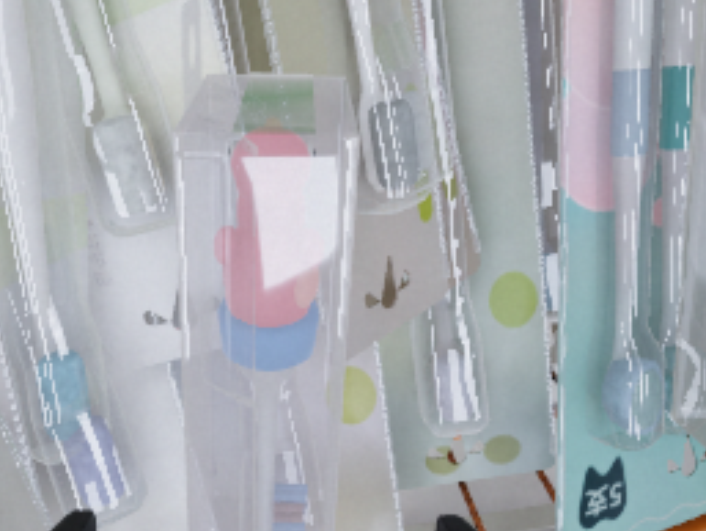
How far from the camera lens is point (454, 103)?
250 mm

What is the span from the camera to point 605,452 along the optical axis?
233mm

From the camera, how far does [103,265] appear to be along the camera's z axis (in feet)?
0.625

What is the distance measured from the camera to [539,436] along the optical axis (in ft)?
0.939

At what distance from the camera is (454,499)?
1.170 m

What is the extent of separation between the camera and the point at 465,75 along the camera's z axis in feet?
0.815

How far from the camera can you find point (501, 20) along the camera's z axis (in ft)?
0.803
